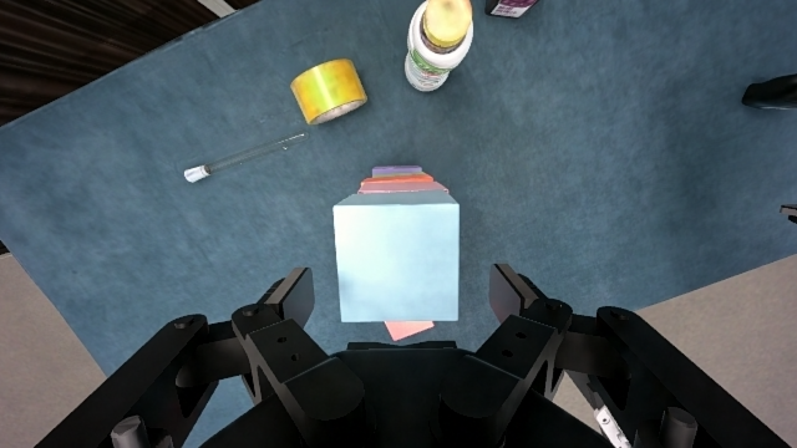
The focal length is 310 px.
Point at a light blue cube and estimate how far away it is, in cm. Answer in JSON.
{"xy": [397, 266], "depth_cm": 17.1}
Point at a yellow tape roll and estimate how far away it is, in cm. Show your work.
Location: (318, 84)
Opposite edges: (298, 104), (358, 77)
Size in the image = √((358 - 298)² + (104 - 77)²) = 66 px
True size ≈ 8.6 cm
Depth = focal length · true size / size in the image = 310 · 8.6 / 66 = 40.4 cm
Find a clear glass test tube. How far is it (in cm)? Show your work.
Location: (303, 135)
Opposite edges: (201, 171), (309, 133)
Size in the image = √((309 - 201)² + (171 - 133)²) = 114 px
True size ≈ 18.1 cm
Depth = focal length · true size / size in the image = 310 · 18.1 / 114 = 49.2 cm
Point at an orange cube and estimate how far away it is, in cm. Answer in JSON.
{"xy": [430, 179], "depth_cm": 29.8}
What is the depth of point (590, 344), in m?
0.096
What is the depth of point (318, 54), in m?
0.454
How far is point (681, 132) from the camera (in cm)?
48.4
